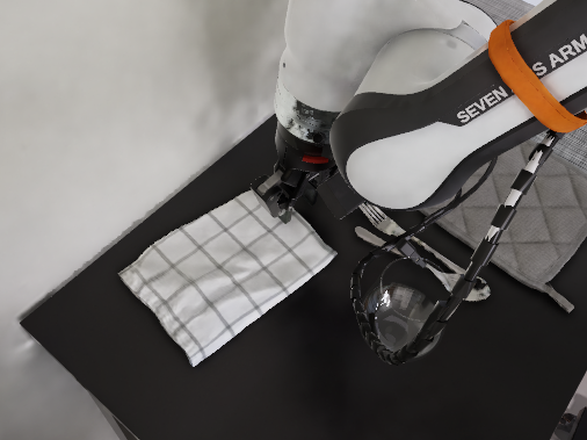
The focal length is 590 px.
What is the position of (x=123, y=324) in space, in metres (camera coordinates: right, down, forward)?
(-0.184, 0.113, 0.637)

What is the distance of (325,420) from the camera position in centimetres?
59.2

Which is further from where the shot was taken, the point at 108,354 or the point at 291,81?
the point at 108,354

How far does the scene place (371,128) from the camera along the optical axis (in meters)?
0.39

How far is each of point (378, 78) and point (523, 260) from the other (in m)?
0.39

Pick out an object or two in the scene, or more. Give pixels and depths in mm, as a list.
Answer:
- white checkered towel [251,271]: 677 mm
- silver fork [393,230]: 726 mm

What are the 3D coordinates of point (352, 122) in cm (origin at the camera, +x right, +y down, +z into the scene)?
(4.0, -6.6, 39.8)

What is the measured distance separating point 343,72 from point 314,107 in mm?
48

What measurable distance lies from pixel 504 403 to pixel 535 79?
1.338 ft

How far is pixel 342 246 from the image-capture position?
2.333 feet

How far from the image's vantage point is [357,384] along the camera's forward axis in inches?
24.20

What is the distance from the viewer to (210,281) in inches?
26.14

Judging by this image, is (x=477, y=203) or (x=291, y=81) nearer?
(x=291, y=81)

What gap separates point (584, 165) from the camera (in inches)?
31.83

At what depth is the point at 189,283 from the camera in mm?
660

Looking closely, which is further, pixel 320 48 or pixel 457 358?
pixel 457 358

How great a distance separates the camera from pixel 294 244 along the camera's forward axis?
702 millimetres

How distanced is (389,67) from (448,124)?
78 millimetres
